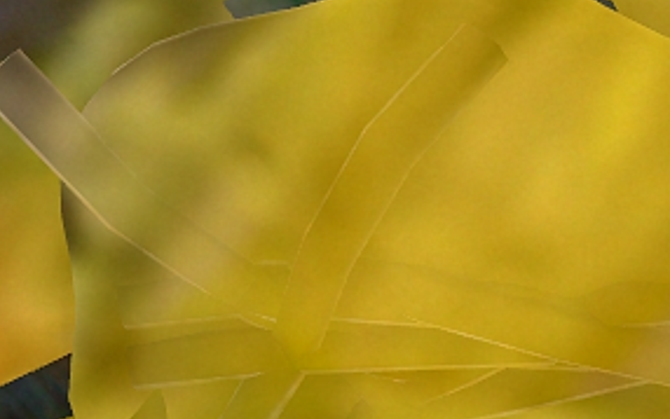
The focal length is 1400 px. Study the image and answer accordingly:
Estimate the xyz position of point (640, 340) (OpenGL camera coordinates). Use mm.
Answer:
(19, -8, -86)

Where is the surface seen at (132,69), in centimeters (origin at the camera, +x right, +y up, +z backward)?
(-1.3, 0.9, -8.8)

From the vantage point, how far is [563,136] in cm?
8.3

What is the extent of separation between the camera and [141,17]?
96 mm

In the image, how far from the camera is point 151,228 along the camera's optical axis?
0.090 m

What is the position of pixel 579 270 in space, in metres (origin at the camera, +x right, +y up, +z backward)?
(0.015, -0.004, -0.085)

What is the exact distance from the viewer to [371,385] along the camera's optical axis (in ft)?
0.309

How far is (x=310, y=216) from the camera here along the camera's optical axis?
0.087 m

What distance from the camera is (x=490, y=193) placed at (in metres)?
0.083

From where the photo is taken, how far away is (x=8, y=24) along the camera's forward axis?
96mm

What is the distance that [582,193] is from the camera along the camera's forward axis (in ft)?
0.272

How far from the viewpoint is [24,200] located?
0.333 feet
